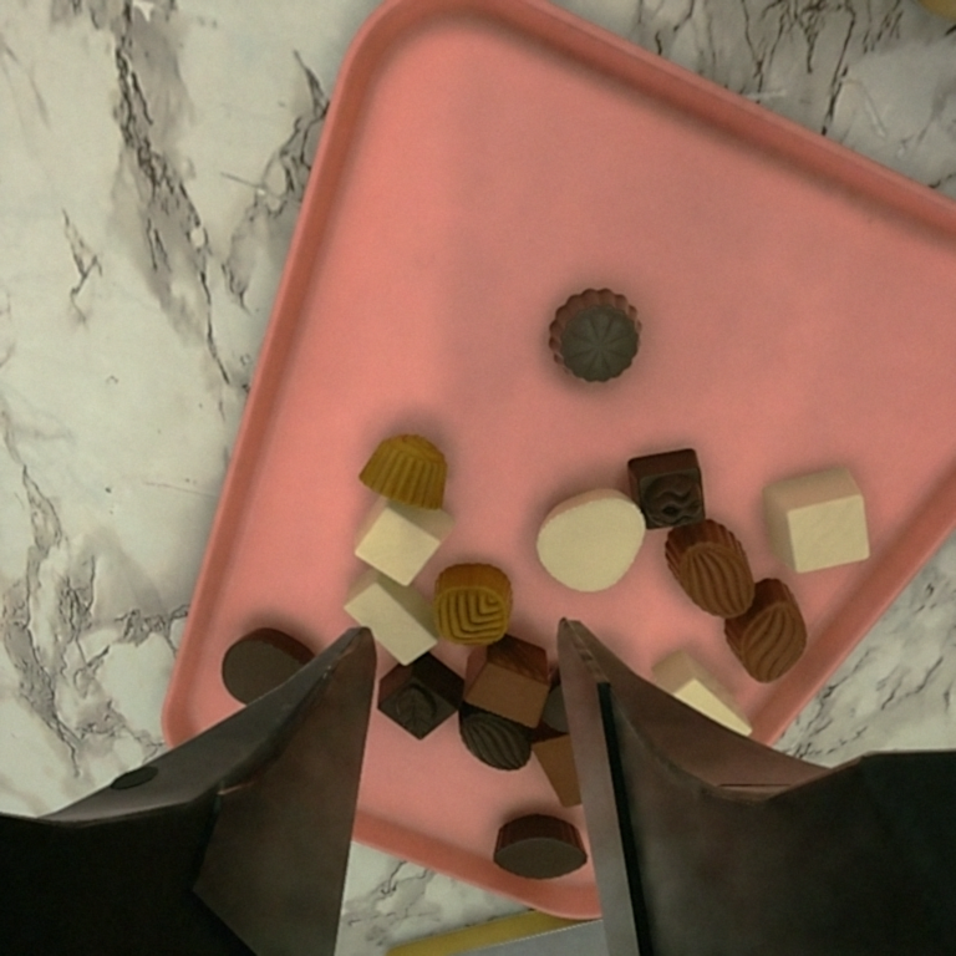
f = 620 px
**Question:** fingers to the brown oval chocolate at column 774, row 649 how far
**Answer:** 13.0 centimetres

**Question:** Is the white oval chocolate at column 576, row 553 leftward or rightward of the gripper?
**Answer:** right

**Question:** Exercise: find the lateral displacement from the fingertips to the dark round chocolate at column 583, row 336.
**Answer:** right 3.4 centimetres

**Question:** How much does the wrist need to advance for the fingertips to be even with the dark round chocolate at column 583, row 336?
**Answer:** 7.6 centimetres

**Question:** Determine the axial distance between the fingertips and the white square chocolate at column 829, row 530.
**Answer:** 4.9 centimetres

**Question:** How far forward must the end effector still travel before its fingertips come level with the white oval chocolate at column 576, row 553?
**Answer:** 5.2 centimetres

